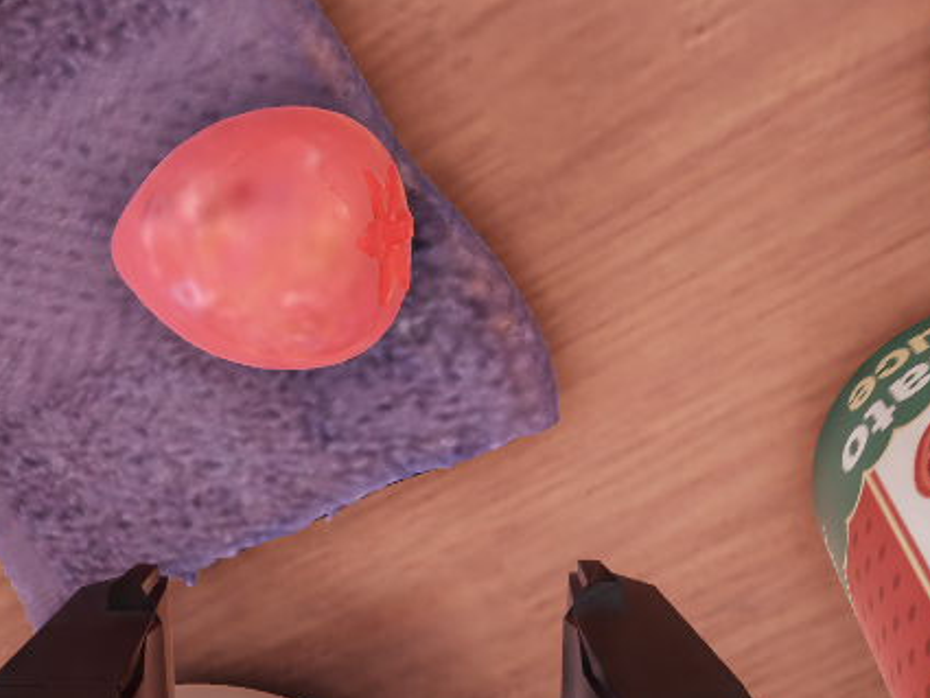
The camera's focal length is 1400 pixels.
Judging by the image, how wide do you think the red rounded toy at column 235, row 208 is? Answer in cm. Round it.
Roughly 4 centimeters
How much distance separates the camera from the red rounded toy at column 235, row 208? Answer in cm. Round it.
Roughly 19 centimeters
